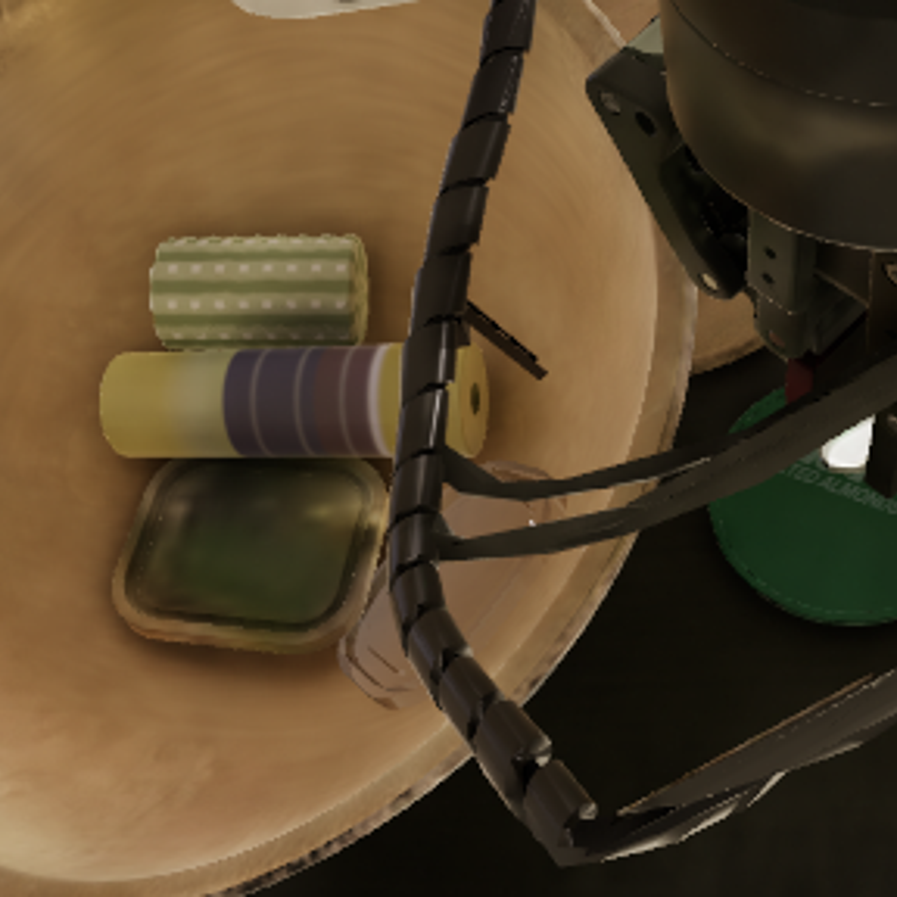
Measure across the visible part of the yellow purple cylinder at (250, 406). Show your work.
Physical size ≈ 4.0 cm
Endpoints: (250, 348), (250, 457)
Size in the image = 457 − 348 = 109 px
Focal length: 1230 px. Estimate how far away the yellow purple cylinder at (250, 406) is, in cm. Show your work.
Depth = focal length × physical size / size in the image = 1230 × 4.0 / 109 = 45.1 cm
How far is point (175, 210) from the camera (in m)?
0.488
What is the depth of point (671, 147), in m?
0.242
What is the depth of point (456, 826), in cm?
42.8
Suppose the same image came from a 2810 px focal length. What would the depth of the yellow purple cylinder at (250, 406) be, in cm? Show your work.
Depth = focal length × physical size / size in the image = 2810 × 4.0 / 109 = 103.1 cm
